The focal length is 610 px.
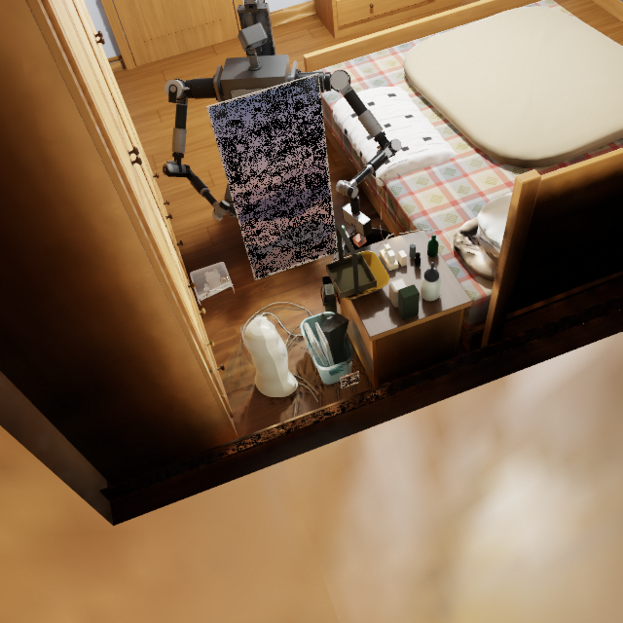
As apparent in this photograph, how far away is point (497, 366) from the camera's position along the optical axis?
2860 mm

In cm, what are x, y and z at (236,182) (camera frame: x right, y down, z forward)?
(-20.0, -34.2, 161.4)

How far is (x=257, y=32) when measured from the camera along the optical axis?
8.611 ft

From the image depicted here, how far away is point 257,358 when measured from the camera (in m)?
2.642

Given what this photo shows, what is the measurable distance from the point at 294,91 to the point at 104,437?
1.584 metres

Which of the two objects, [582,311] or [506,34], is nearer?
[582,311]

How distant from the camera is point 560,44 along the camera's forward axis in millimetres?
3490

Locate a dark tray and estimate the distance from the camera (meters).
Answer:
(347, 280), 2.559 meters

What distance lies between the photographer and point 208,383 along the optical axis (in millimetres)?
2372

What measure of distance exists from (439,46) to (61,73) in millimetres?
2834

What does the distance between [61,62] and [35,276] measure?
24.96 inches

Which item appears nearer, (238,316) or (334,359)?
(334,359)

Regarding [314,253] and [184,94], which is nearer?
[314,253]

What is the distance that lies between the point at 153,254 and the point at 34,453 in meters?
0.821

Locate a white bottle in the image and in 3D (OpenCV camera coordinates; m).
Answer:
(429,281), at (0.477, -0.120, 2.460)

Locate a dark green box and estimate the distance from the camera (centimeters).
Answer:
(407, 305), 242.7 centimeters

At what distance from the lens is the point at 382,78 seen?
3.663 metres

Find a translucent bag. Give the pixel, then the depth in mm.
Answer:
(211,283), 3290 mm

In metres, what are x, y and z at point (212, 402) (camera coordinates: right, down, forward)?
(-0.402, 0.371, 2.483)

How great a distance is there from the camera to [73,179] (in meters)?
1.521

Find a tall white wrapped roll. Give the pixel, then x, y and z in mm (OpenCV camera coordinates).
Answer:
(271, 353), at (-173, 181, 2608)

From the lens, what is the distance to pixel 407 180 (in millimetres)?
3097
